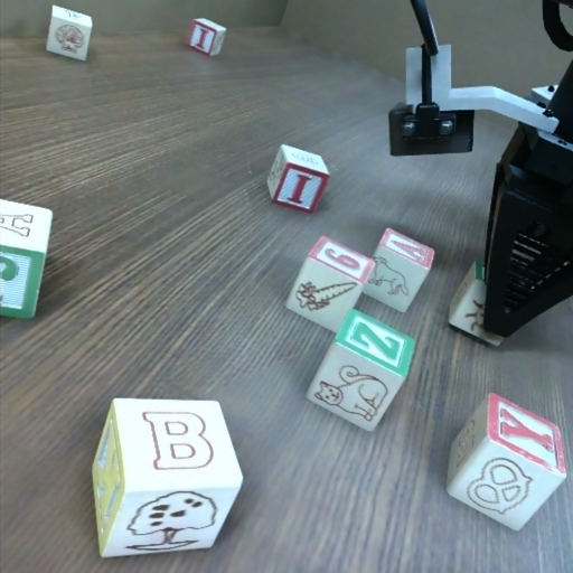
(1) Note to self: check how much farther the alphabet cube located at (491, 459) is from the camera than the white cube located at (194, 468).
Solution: The alphabet cube located at (491, 459) is farther by 5.9 centimeters.
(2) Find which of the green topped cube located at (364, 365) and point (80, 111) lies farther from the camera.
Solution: My answer is point (80, 111).
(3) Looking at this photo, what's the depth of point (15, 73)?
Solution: Close to 41.5 centimeters.
